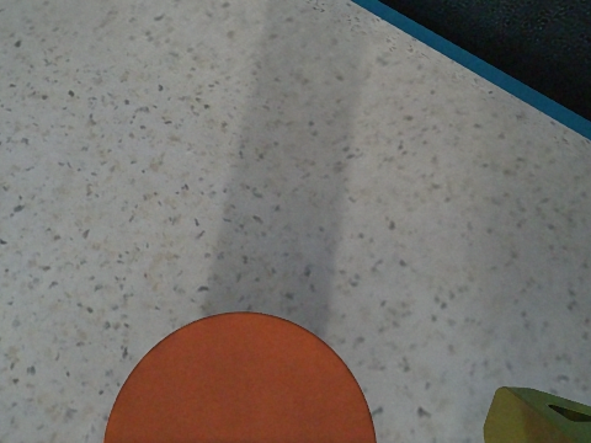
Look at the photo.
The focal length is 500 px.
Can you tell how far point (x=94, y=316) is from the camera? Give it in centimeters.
20.2 centimeters
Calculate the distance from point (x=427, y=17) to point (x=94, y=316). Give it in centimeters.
24.2 centimeters
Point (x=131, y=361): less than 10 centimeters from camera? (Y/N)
N
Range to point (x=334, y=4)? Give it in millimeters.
284 millimeters
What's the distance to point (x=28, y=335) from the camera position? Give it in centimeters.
19.6 centimeters
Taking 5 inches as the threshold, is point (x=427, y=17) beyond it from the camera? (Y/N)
Y
